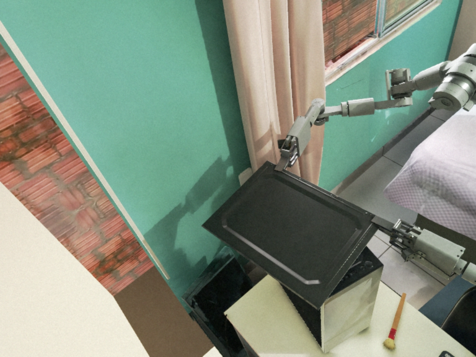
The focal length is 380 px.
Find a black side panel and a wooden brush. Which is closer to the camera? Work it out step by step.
Black side panel: pixel (263, 216), depth ~ 106.8 cm
Wooden brush: pixel (390, 338), depth ~ 120.4 cm
Compare the depths: 106.8 < 120.4
Closer to the camera: black side panel
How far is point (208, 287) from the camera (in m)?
1.658
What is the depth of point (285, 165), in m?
1.175
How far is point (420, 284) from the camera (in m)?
2.050
